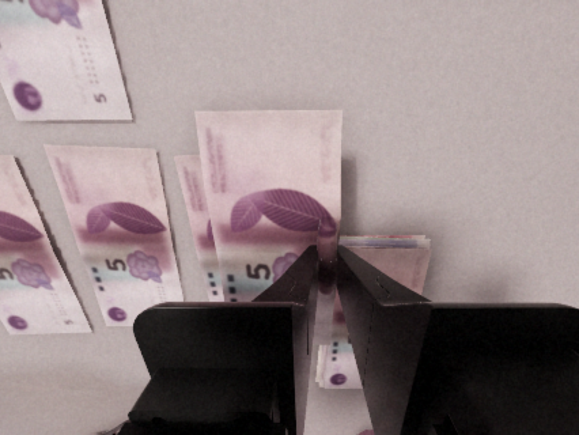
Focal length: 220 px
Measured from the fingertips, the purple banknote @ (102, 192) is 14.3cm away.
